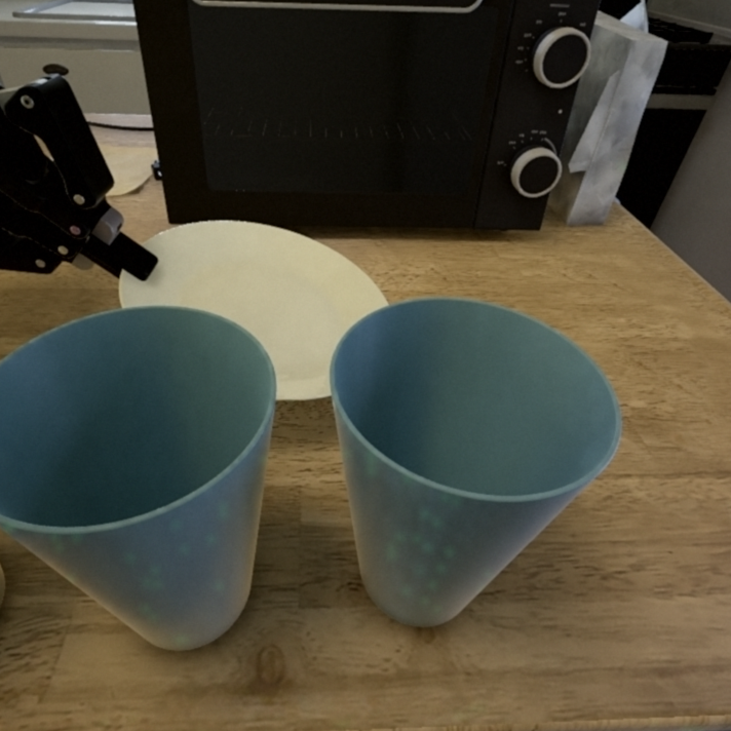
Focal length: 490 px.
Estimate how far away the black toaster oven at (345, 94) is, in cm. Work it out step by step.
Real size ≈ 35.6 cm
Edge pixels: (146, 91), (574, 99)
Size in pixels = √((574 − 146)² + (99 − 91)²) = 428 px
Distance from the camera = focal length × real size ÷ size in pixels = 490 × 35.6 ÷ 428 = 40.8 cm
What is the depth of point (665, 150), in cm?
164.3
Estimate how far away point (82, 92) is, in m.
1.509
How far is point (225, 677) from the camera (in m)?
0.199
